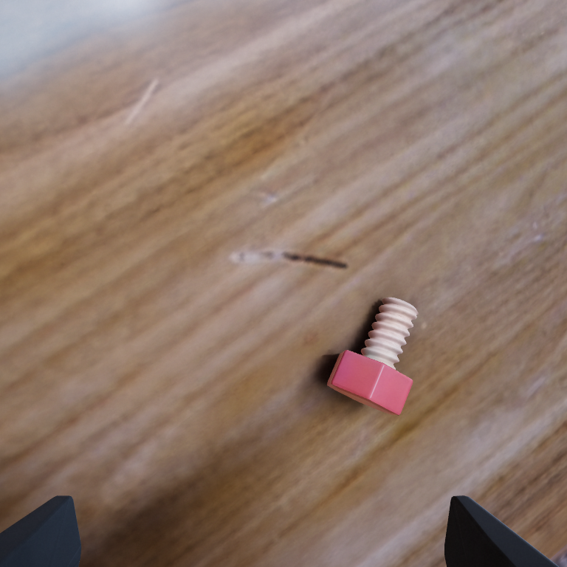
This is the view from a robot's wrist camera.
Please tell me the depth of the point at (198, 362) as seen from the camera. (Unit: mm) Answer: Its depth is about 165mm.
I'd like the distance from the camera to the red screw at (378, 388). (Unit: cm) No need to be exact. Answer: It's roughly 16cm from the lens.
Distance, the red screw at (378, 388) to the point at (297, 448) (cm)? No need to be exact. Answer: Close to 4cm.
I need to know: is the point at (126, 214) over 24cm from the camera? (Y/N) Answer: N.
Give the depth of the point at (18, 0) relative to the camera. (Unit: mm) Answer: Its depth is about 127mm.
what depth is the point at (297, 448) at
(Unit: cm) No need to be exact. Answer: It's 18cm away.
